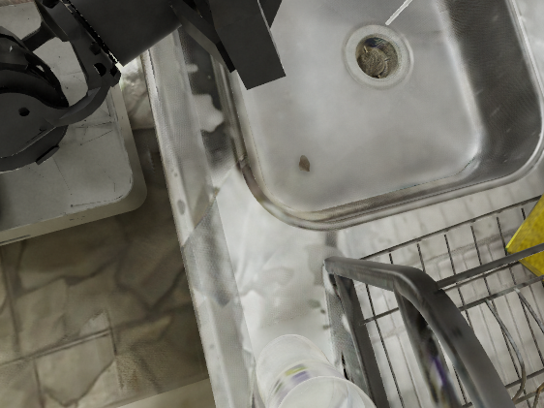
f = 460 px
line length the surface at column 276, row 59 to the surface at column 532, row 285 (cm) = 40
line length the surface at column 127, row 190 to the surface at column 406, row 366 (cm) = 79
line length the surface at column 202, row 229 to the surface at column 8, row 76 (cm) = 23
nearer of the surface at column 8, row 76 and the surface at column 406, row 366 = surface at column 8, row 76
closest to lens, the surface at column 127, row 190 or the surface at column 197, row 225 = surface at column 197, row 225
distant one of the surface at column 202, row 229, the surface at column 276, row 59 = surface at column 202, row 229
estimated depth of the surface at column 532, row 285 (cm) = 47
